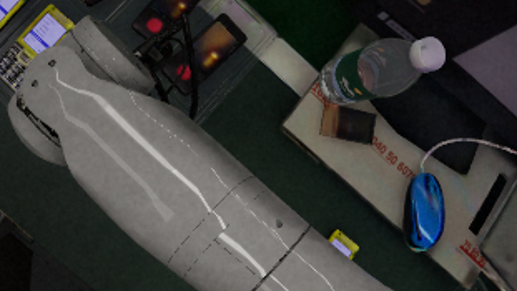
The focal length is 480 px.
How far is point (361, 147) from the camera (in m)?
0.688
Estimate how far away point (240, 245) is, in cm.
26.6
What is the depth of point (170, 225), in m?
0.270
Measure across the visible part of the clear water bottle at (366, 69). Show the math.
Physical size ≈ 6.5 cm
Edges: (360, 48), (376, 98)
Apparent size = √((376 − 360)² + (98 − 48)²) = 52 px
